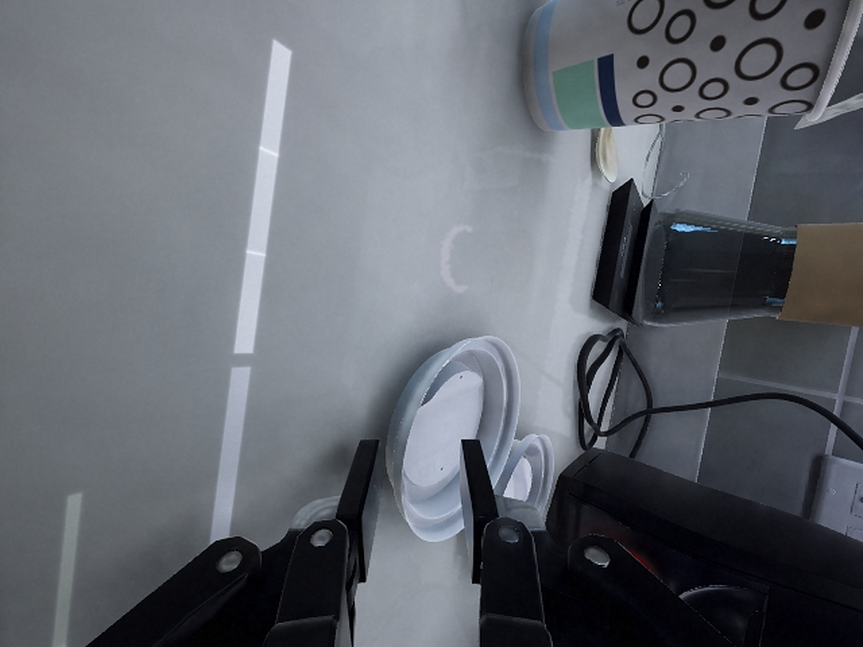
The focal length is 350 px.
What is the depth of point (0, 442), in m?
0.065
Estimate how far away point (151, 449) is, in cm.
8.3
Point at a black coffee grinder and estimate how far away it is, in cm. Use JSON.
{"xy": [825, 615], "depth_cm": 23.2}
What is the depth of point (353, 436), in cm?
13.1
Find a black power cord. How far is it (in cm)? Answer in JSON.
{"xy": [852, 436], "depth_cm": 29.6}
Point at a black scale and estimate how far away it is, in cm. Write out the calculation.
Location: (612, 291)
Opposite edges: (621, 316), (629, 179)
Size in pixels = √((629 − 621)² + (316 − 179)²) = 137 px
Actual size ≈ 13.0 cm
Depth = focal length × actual size ÷ size in pixels = 350 × 13.0 ÷ 137 = 33.2 cm
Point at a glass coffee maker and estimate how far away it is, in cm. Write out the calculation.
Location: (792, 282)
Opposite edges: (751, 316), (752, 221)
Size in pixels = √((752 − 751)² + (316 − 221)²) = 95 px
Actual size ≈ 9.0 cm
Depth = focal length × actual size ÷ size in pixels = 350 × 9.0 ÷ 95 = 33.2 cm
